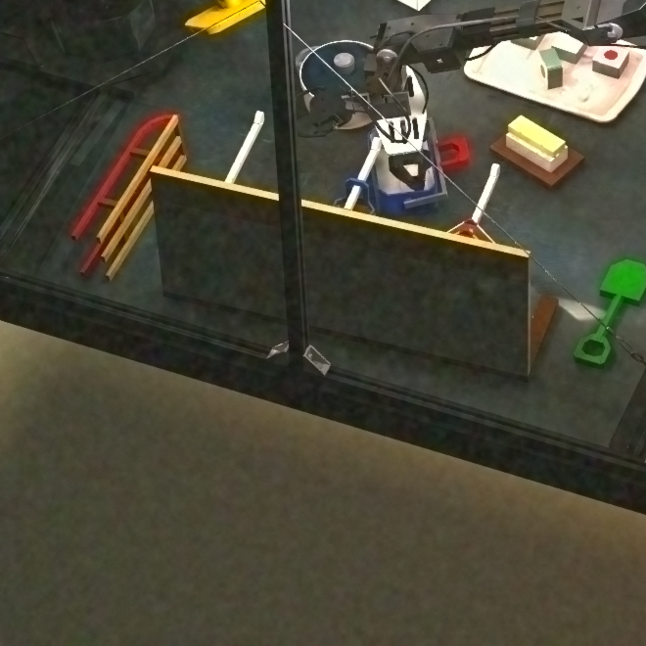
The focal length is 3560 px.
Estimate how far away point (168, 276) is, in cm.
435.8
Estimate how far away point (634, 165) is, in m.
4.54
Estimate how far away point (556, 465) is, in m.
4.22
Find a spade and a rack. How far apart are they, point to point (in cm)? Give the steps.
Spade: pixel (626, 283), depth: about 438.6 cm
Rack: pixel (346, 249), depth: about 421.7 cm
Difference in the image plane: about 34.1 cm
Depth difference = 438.6 - 421.7 = 16.9 cm
Straight-line distance = sqrt(difference in the image plane^2 + depth difference^2) = sqrt(34.1^2 + 16.9^2) = 38.1 cm
